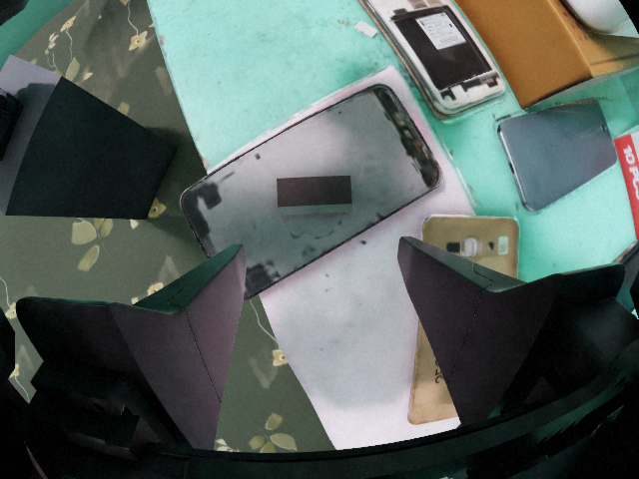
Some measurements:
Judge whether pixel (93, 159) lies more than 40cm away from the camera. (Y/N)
N.
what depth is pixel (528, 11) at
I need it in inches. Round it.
Around 5in.
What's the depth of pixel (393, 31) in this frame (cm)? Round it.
17cm or so.
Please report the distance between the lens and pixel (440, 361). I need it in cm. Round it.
Depth: 8cm.
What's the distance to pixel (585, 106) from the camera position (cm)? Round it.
The camera is 19cm from pixel (585, 106).
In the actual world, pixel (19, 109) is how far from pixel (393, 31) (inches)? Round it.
Straight line: 13in.
